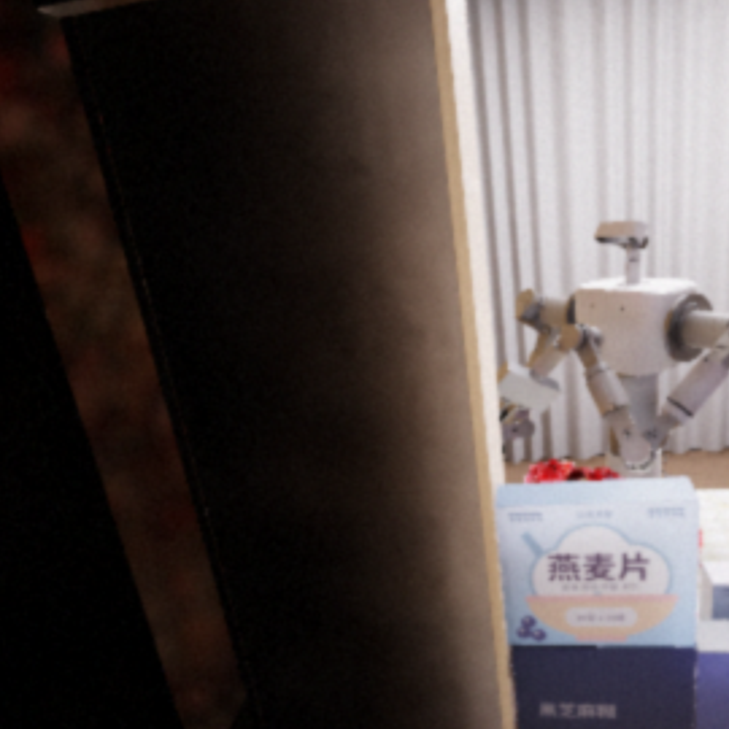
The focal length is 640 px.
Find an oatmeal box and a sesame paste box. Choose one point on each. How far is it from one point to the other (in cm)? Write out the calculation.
Oatmeal box: pixel (592, 538), depth ≈ 87.9 cm
Sesame paste box: pixel (641, 697), depth ≈ 96.1 cm
Gap across the image ≈ 26.9 cm
Depth gap = 96.1 - 87.9 = 8.2 cm
Total distance = sqrt(gap across the image^2 + depth gap^2) = sqrt(26.9^2 + 8.2^2) = 28.1 cm
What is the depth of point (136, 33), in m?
0.725
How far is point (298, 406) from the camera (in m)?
0.866
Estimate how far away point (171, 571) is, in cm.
113.5
